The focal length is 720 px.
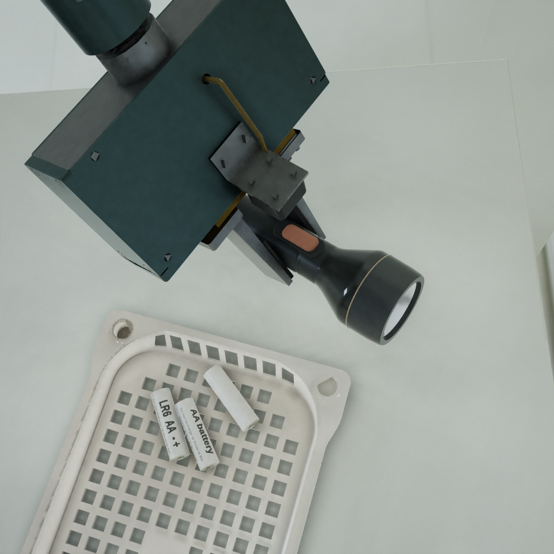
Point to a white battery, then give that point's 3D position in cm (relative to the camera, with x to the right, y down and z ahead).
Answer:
[227, 397], at (-3.4, 8.3, 50.0)

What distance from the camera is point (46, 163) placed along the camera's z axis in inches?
13.46

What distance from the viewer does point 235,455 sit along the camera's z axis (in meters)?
0.500

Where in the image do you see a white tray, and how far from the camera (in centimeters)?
(69,483), 49.2 centimeters

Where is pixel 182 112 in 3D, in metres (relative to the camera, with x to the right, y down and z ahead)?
(-0.046, -0.081, 0.356)

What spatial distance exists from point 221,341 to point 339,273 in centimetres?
11.7

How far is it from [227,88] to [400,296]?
14.8cm

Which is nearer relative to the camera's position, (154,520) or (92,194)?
(92,194)

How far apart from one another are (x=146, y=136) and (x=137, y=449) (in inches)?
9.90

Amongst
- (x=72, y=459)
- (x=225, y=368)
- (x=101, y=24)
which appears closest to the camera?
(x=101, y=24)

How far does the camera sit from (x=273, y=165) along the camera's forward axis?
383mm

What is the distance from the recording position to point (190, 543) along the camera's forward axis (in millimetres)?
483

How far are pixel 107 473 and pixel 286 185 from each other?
0.843 ft

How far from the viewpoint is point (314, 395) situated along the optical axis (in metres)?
0.479

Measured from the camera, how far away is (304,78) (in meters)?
0.401

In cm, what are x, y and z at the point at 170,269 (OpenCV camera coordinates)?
(-5.6, -0.4, 37.9)

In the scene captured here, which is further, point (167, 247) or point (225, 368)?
point (225, 368)

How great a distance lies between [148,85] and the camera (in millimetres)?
339

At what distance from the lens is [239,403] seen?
0.498 metres
